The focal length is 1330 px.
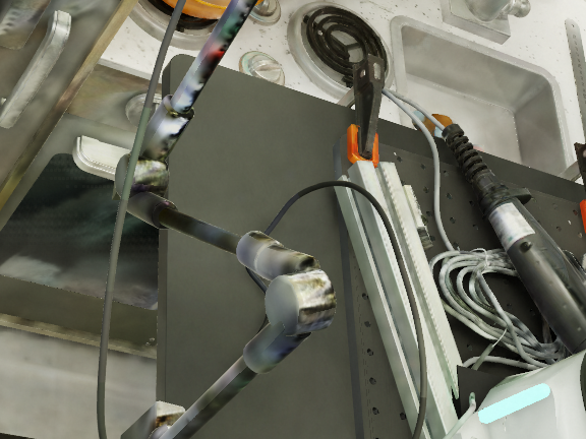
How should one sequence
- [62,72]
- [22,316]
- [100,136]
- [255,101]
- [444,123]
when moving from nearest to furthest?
[255,101] < [62,72] < [100,136] < [444,123] < [22,316]

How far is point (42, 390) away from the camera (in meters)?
1.73

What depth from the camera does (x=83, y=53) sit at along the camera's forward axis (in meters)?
1.29

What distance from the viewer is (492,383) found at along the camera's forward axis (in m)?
1.03

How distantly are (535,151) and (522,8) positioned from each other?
0.576ft

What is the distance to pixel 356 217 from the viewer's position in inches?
42.78

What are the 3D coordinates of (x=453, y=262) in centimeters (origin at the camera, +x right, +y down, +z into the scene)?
(13.4, 3.6, 110.6)

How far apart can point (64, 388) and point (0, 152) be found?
437mm

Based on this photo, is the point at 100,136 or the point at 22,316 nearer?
the point at 100,136

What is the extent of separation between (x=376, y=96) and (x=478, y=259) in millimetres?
166

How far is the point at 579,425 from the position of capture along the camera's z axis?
92.3cm

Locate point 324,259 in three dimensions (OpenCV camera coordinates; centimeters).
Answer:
(2.5, 3.3, 108.5)

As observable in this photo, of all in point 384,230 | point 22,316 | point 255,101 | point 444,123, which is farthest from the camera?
point 22,316

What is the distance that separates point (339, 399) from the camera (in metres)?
1.02

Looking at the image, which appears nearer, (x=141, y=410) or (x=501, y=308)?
(x=501, y=308)

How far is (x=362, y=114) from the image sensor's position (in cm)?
115.7

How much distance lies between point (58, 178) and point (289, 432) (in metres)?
0.58

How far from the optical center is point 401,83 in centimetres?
149.8

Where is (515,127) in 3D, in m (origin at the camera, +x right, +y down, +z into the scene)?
(0.281, -0.116, 1.673)

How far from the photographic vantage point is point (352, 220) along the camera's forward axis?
1.09 metres

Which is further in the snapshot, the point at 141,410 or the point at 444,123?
the point at 141,410

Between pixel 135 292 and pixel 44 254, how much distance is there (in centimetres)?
13.9

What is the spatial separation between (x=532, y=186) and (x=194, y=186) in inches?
14.76
